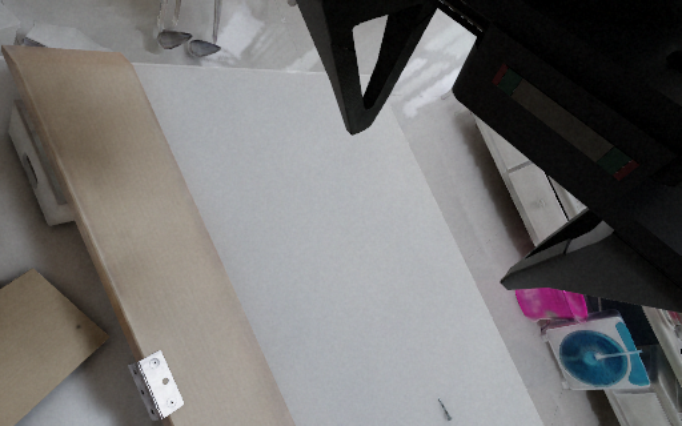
- Out of the spot at x=393, y=272 and the spot at x=63, y=340, which one is the farther away?
(A) the spot at x=393, y=272
(B) the spot at x=63, y=340
- A
- Out of the long light wooden plank located at x=160, y=245 and the spot at x=370, y=406, which one is the farther away?
(A) the long light wooden plank located at x=160, y=245
(B) the spot at x=370, y=406
- B
- Out of the spot at x=119, y=281 and the spot at x=589, y=183, which one is the farther away?
(A) the spot at x=589, y=183
(B) the spot at x=119, y=281
- B
- Out of the spot at x=1, y=304 and the spot at x=208, y=16, which one is the farther away?
(A) the spot at x=208, y=16
(B) the spot at x=1, y=304
- A
- Measure the long light wooden plank located at x=160, y=245 to the spot at x=589, y=183, straight line.
(A) 417 mm
(B) 275 mm
(C) 633 mm
(D) 181 mm
- B
- Please compute the straight-line distance between the spot at x=1, y=304 and the spot at x=370, y=406.
(A) 363 mm
(B) 1297 mm
(C) 687 mm
- A
